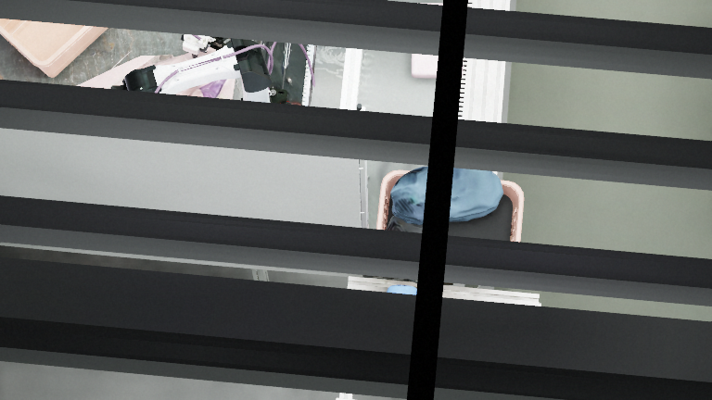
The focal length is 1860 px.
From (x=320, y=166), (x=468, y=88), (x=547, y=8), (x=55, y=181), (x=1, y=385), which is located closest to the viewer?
(x=320, y=166)

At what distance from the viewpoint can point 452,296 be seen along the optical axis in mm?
4335

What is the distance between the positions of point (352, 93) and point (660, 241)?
6.377 ft

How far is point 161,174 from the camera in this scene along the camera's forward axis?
3.848 meters

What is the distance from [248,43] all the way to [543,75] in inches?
58.44

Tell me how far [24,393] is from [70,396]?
12.7 centimetres

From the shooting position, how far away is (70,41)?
4.384 metres

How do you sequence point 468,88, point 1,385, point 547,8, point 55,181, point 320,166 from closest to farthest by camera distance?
point 320,166
point 55,181
point 468,88
point 1,385
point 547,8

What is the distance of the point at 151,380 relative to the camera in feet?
16.569

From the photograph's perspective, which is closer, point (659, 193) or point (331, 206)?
point (331, 206)

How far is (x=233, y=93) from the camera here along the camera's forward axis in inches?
175.91

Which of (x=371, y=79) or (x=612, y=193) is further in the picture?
(x=612, y=193)

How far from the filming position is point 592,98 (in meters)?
5.290

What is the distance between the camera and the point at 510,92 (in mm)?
5300

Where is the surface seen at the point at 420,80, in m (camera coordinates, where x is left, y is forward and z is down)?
(-0.156, 4.493, -0.290)

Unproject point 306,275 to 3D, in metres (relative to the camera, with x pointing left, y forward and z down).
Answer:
(0.137, 5.138, 0.209)

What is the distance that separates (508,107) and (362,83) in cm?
89.6

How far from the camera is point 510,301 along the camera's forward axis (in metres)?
4.330

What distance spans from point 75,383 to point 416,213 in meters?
1.341

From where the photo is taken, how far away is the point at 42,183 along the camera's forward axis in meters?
3.985

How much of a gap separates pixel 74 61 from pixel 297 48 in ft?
1.781

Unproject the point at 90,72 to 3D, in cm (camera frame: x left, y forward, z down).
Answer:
(64.5, 451.8, -31.0)

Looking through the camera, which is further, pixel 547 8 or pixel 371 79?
pixel 547 8
